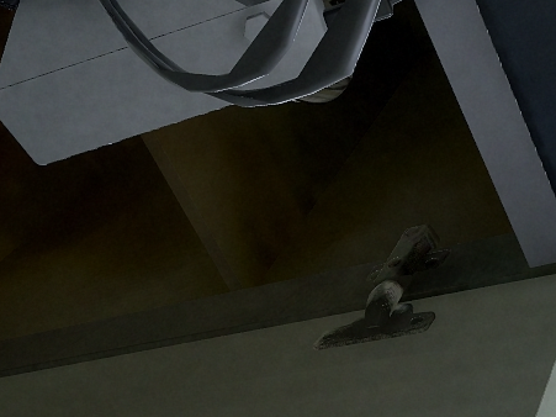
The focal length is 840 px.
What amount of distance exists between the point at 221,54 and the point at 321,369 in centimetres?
14.7

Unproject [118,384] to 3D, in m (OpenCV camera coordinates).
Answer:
(-0.085, 0.094, 0.478)

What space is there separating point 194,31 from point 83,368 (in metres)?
0.275

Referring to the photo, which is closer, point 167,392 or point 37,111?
point 37,111

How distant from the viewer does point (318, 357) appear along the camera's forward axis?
396mm

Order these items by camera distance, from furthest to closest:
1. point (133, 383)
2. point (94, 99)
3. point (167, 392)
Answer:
point (133, 383)
point (167, 392)
point (94, 99)

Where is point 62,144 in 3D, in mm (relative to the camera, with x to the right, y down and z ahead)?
(-88, -27, 359)

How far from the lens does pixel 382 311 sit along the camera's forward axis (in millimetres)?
397

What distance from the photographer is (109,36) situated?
33.6 cm

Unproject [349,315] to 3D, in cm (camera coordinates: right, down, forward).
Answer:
(3.7, 5.4, 43.1)

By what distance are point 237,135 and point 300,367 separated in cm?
21.4

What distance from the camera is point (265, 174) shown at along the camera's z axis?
0.582 metres

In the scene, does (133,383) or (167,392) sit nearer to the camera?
(167,392)

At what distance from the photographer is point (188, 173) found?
51.8cm

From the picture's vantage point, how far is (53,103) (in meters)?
0.351

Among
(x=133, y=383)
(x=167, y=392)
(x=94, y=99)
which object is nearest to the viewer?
(x=94, y=99)

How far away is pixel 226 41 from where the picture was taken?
1.080 ft

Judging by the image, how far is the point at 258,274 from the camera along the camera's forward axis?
1.814 ft

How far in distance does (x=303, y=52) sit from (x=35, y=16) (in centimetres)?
10.6

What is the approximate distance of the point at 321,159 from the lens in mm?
645

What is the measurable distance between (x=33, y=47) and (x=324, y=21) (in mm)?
116

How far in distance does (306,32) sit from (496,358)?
14.6 centimetres
